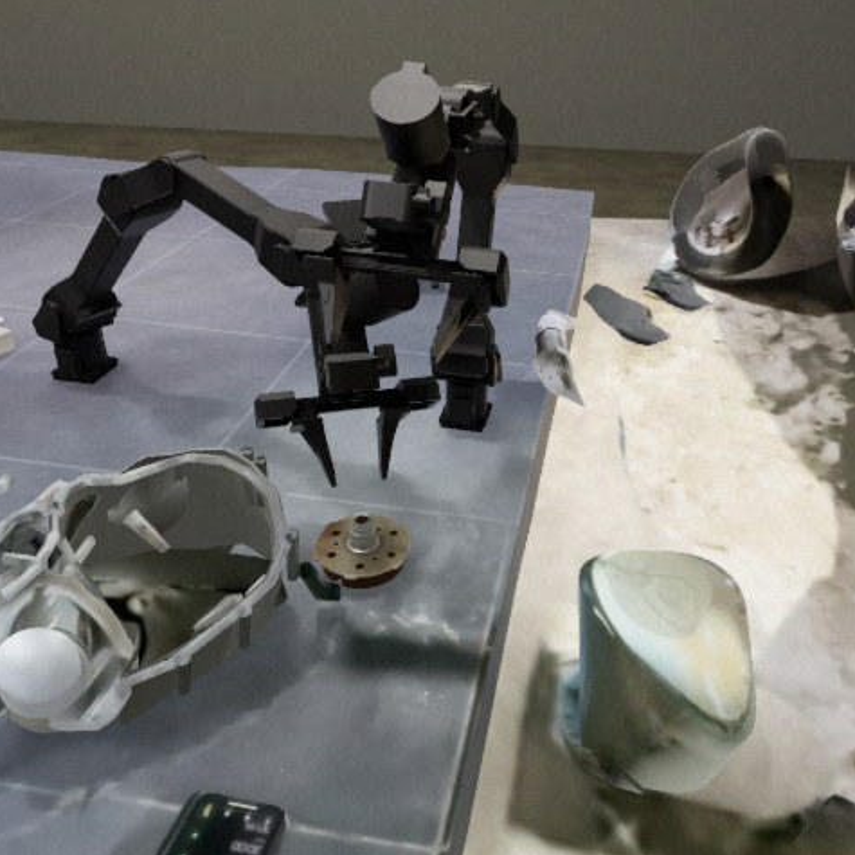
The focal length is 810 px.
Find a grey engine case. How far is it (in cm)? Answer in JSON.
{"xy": [173, 576], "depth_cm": 73.3}
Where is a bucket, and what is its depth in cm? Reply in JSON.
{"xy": [656, 609], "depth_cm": 78.5}
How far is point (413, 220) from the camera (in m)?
0.641
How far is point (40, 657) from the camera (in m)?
0.593
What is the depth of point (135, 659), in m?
0.647
